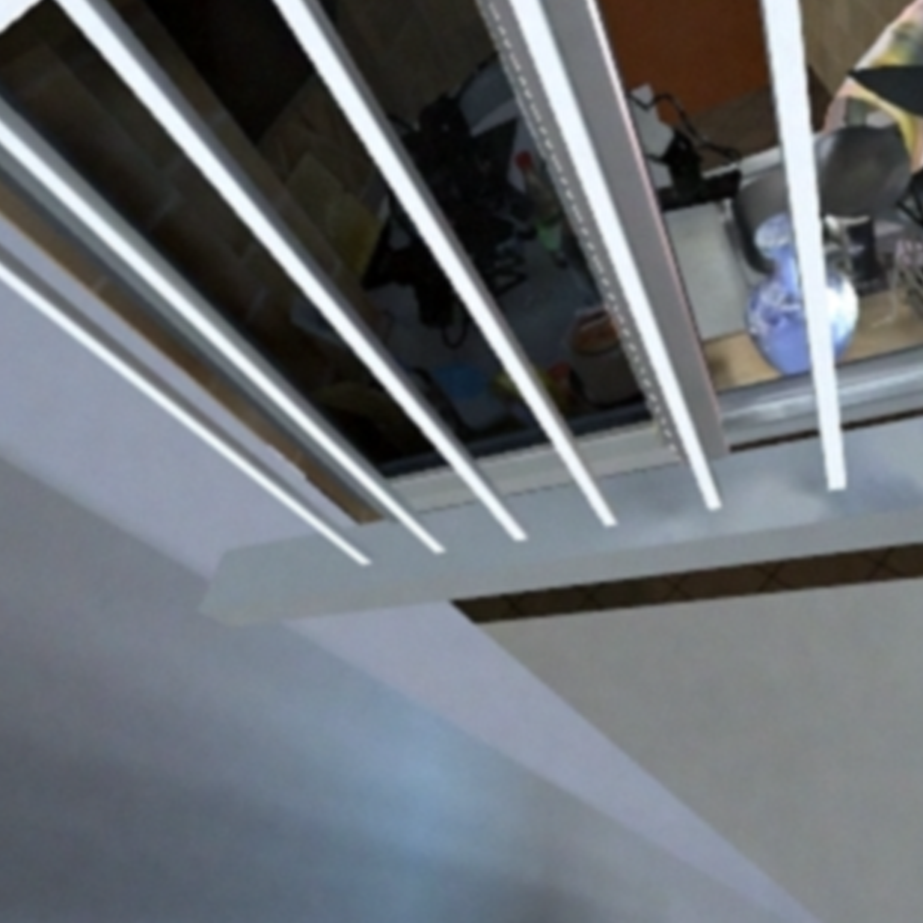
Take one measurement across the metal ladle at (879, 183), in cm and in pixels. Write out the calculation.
Physical span ≈ 7.3 cm
Edge pixels: (872, 216), (891, 133)
Span in pixels = sqrt((891 - 872)^2 + (216 - 133)^2) = 85 px
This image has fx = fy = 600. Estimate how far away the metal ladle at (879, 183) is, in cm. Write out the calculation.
Depth = focal length * physical span / span in pixels = 600 * 7.3 / 85 = 51.5 cm
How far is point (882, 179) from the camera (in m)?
0.533
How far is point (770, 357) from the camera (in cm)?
73.0
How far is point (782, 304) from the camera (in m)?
0.681
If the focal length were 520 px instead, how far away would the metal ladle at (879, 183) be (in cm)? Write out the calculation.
Depth = focal length * physical span / span in pixels = 520 * 7.3 / 85 = 44.7 cm
